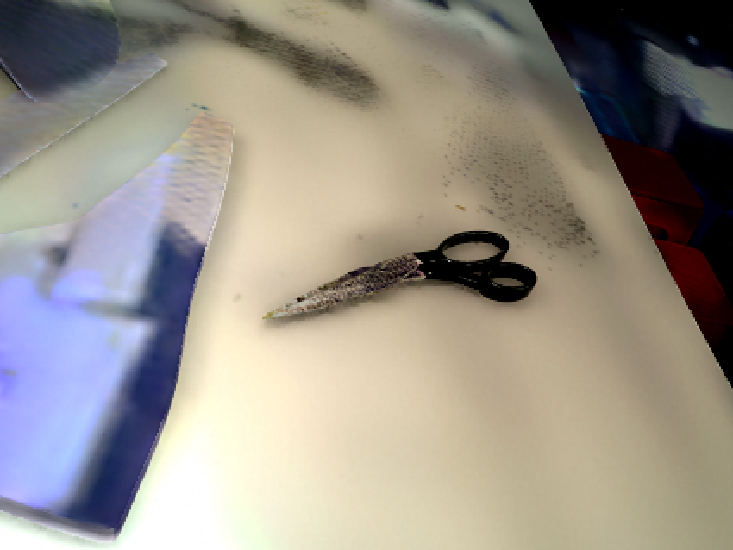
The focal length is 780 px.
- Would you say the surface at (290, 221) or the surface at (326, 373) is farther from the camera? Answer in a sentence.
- That would be the surface at (290, 221).
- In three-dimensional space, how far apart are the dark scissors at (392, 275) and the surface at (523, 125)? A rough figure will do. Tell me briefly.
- Around 16 inches, point to point.
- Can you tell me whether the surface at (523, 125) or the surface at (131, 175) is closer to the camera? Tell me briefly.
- the surface at (131, 175)
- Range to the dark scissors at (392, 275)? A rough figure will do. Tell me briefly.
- About 25 inches from the camera.
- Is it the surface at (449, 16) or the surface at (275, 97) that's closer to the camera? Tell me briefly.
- Should be the surface at (275, 97).
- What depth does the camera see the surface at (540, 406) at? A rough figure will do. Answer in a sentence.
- The depth is 23 inches.
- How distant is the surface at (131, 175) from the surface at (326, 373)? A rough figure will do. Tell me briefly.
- About 10 inches, straight-line.
